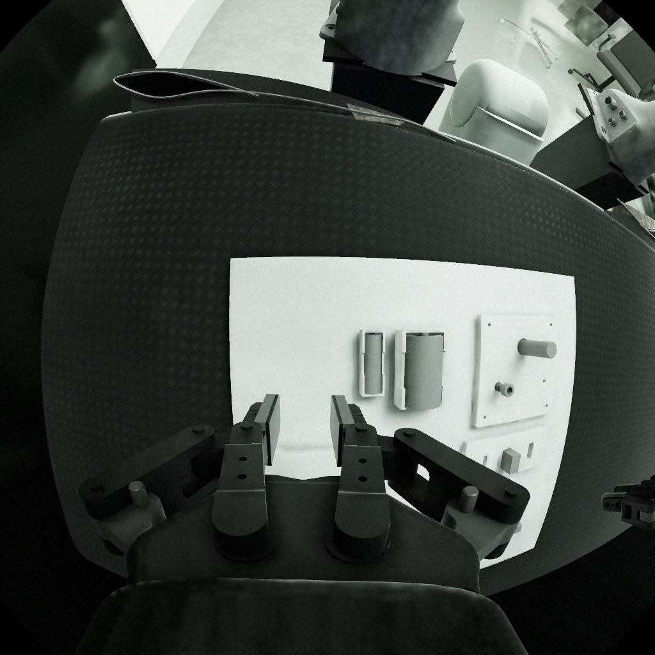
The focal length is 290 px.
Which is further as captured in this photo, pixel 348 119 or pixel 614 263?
pixel 614 263

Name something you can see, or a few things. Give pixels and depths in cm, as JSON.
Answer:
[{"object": "gray thin rod", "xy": [372, 361], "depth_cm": 23.4}, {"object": "gray thick cylinder", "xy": [427, 350], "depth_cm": 21.9}, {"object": "gray peg", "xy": [540, 347], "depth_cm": 21.9}]

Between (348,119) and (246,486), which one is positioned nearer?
(246,486)

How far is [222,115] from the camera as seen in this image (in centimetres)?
24.3

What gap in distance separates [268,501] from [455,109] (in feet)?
1.902

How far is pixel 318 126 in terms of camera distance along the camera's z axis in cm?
25.1

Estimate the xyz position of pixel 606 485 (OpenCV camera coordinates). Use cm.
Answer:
(48.0, 27.2, 28.8)

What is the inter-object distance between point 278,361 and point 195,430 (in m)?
0.145

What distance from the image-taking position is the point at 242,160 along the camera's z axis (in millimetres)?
246

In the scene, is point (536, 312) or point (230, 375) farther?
point (536, 312)

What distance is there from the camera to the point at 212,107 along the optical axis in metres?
0.242

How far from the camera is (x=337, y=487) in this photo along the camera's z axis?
76 millimetres

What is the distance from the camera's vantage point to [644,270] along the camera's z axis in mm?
292

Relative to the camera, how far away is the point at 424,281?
0.252 metres

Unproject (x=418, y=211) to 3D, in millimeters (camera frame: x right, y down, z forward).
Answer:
(87, -111, 258)

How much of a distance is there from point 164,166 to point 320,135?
0.164 m

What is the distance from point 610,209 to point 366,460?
1962 mm

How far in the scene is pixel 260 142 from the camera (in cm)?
24.7
